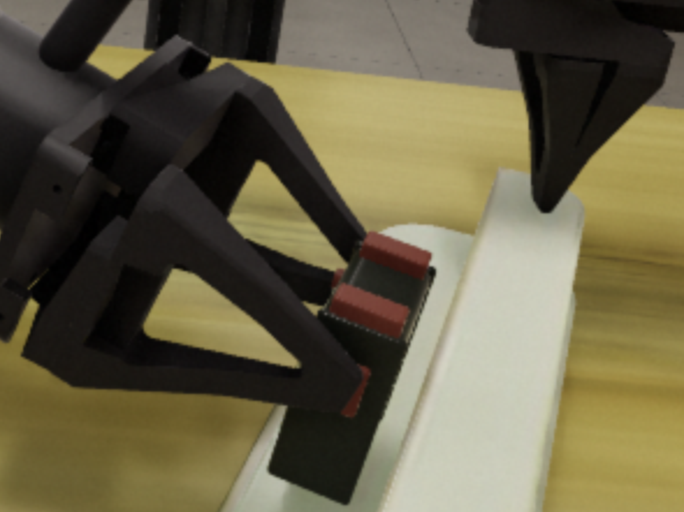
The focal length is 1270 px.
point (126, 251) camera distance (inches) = 12.6
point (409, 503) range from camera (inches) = 13.4
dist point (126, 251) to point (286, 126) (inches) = 3.5
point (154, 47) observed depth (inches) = 37.2
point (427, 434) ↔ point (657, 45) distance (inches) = 7.1
